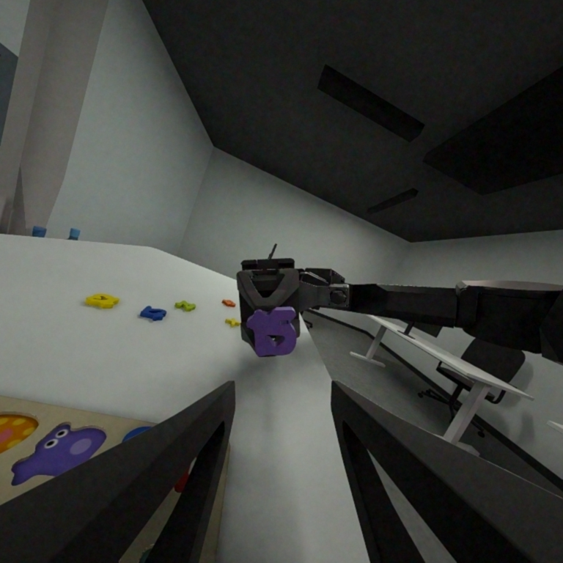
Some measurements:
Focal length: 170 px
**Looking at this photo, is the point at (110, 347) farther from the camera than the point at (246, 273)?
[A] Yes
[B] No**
[A] Yes

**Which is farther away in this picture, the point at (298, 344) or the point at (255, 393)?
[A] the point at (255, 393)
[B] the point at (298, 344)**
[B] the point at (298, 344)

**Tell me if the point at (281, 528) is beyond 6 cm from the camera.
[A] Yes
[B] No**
[A] Yes

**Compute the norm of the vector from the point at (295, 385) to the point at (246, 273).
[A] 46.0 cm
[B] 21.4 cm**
[B] 21.4 cm

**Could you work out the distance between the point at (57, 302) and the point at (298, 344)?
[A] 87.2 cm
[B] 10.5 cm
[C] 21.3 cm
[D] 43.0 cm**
[D] 43.0 cm

